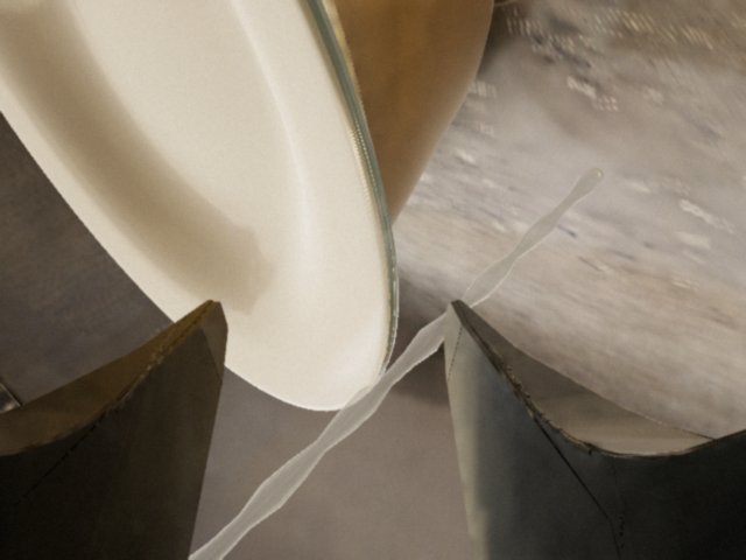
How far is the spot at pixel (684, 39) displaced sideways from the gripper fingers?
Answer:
3.3 in to the right
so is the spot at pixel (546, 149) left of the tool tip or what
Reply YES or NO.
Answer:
NO
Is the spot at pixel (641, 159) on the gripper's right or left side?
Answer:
Right
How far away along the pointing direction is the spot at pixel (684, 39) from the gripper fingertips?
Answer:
2.3 in
